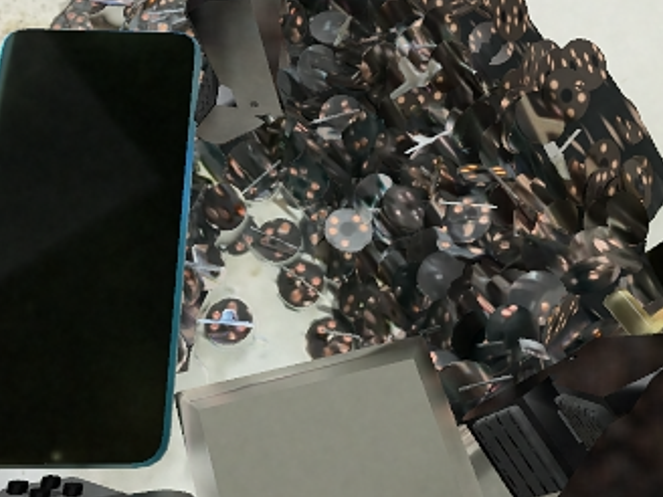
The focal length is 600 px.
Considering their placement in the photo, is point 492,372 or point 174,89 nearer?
point 174,89

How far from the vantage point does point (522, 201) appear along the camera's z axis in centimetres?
28.4

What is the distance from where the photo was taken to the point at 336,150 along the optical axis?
333 millimetres

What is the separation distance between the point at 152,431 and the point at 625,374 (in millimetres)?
142

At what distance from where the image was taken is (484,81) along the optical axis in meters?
0.324

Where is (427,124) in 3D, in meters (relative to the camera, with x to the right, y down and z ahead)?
(0.053, -0.068, 0.330)

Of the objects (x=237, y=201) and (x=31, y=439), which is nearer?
(x=31, y=439)

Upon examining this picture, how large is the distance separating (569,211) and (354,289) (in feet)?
0.366

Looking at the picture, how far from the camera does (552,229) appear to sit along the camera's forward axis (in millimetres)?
274

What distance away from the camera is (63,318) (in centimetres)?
19.7

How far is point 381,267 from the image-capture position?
0.308m

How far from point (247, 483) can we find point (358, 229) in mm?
189

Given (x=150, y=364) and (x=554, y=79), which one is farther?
(x=554, y=79)

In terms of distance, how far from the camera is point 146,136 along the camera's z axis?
0.220 meters

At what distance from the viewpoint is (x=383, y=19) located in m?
0.335

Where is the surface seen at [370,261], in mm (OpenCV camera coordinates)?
(21, 7, 311)

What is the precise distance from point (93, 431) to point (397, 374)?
10.1 centimetres
